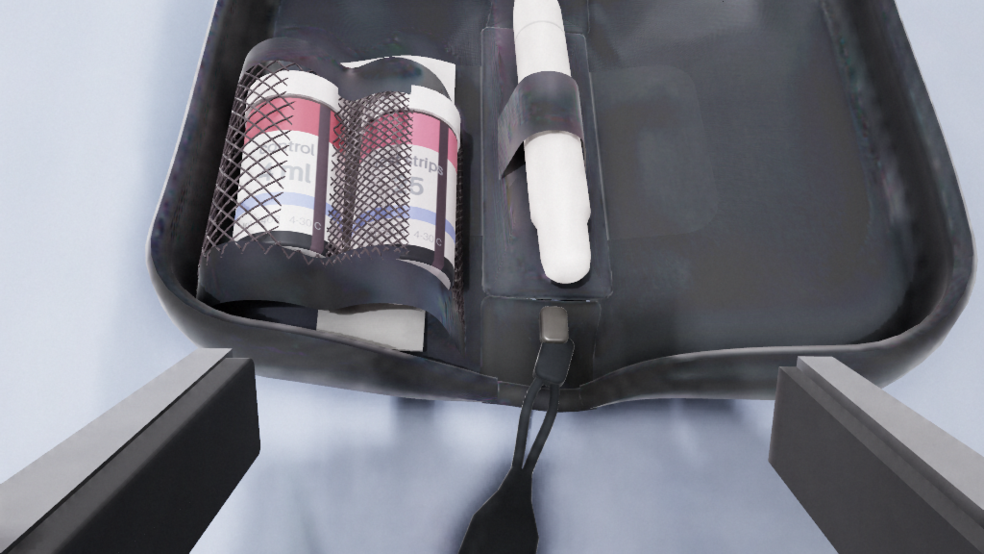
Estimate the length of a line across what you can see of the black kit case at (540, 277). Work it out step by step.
Actual size ≈ 18.0 cm
Edges: (149, 277), (976, 277)
Size in the image = 976 - 149 = 827 px
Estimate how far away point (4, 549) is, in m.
0.044
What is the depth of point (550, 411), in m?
0.161
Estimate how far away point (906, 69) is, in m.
0.175
